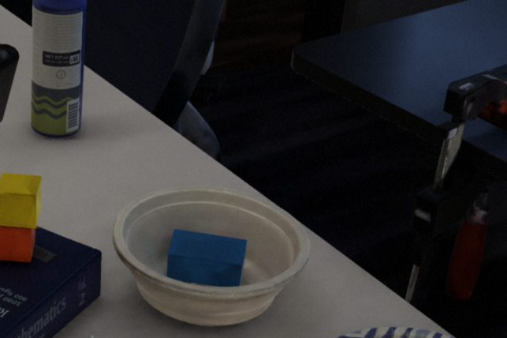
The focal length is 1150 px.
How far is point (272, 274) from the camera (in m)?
0.935
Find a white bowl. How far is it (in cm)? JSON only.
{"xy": [143, 237], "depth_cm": 94.1}
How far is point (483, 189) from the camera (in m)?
0.931
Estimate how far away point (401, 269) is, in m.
2.368
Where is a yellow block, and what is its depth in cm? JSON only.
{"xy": [18, 205], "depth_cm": 85.2}
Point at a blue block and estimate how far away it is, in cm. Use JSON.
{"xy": [197, 252], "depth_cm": 92.2}
